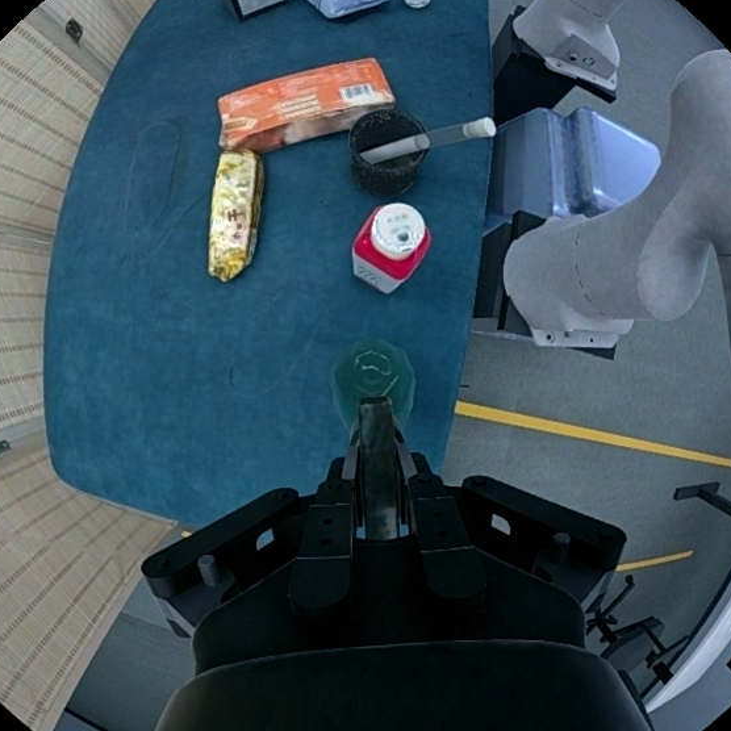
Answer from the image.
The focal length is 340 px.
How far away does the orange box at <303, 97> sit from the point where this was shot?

About 34.3 centimeters

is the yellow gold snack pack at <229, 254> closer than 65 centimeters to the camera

Yes

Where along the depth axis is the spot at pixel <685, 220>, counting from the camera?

About 13.8 centimeters

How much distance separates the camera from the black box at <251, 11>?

About 34.3 centimeters

